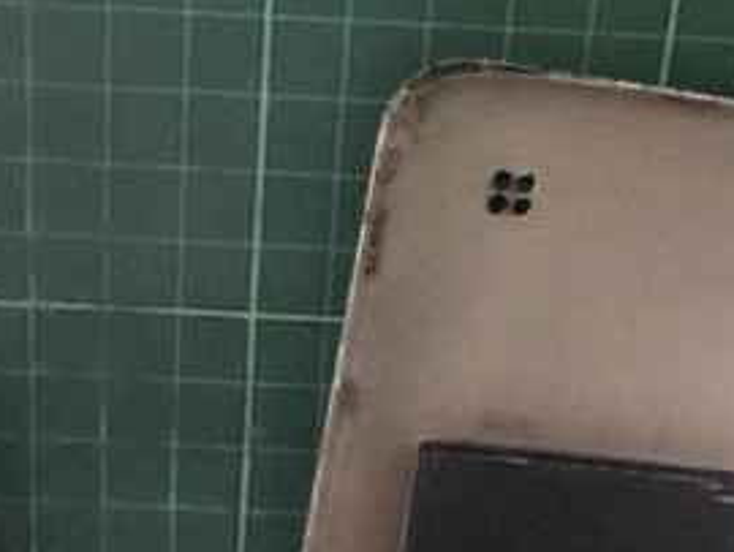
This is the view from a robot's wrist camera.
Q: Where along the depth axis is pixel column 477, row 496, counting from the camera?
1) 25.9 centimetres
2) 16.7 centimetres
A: 2
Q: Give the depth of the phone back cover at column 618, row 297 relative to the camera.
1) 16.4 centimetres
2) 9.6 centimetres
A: 1
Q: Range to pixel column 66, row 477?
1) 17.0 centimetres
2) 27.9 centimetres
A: 1
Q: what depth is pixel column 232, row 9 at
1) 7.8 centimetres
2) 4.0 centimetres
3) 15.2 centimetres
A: 3
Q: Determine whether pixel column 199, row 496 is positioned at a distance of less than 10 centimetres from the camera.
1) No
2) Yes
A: 1
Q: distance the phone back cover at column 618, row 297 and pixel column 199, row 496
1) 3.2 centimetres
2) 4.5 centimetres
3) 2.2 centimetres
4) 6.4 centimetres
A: 4
